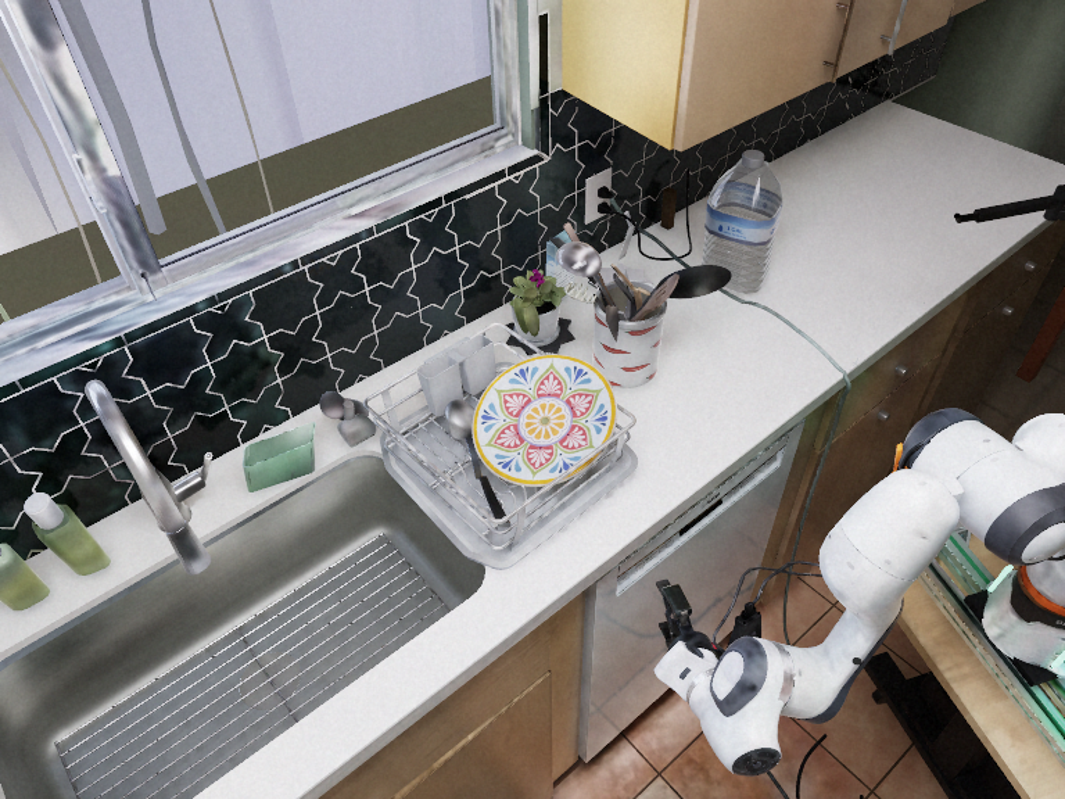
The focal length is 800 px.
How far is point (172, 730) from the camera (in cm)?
135.1
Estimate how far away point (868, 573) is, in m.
0.969
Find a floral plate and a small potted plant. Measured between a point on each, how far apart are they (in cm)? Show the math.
Floral plate: at (563, 394), depth ~ 144.9 cm
Small potted plant: at (538, 312), depth ~ 165.8 cm
Offset across the image ~ 17.5 cm
Depth offset = 165.8 - 144.9 = 20.9 cm
Straight-line distance = sqrt(offset across the image**2 + depth offset**2) = sqrt(17.5**2 + 20.9**2) = 27.3 cm
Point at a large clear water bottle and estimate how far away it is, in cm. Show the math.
Pixel: (752, 224)
Edges: (706, 217), (776, 232)
Apparent size = sqrt((776 - 706)**2 + (232 - 217)**2) = 72 px
True size ~ 15.3 cm
Depth = focal length * true size / apparent size = 800 * 15.3 / 72 = 170.0 cm
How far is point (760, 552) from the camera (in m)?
1.951
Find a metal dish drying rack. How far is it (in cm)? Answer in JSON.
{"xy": [451, 483], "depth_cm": 128.6}
